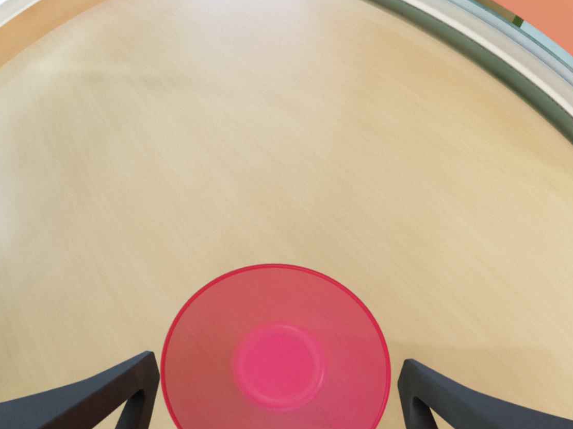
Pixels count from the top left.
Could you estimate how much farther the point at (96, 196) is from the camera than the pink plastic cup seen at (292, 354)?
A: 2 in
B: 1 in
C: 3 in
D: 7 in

A: 2 in

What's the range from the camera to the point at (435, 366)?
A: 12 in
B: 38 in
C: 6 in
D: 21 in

C: 6 in

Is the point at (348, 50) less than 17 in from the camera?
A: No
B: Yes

B: Yes

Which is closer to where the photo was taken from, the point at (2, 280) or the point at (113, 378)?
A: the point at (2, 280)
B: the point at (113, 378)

B: the point at (113, 378)

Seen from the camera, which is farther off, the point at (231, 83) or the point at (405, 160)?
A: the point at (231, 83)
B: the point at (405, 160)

A: the point at (231, 83)

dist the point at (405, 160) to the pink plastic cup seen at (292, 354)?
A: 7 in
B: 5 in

A: 7 in

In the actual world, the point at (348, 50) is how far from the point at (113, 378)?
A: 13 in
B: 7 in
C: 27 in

A: 13 in

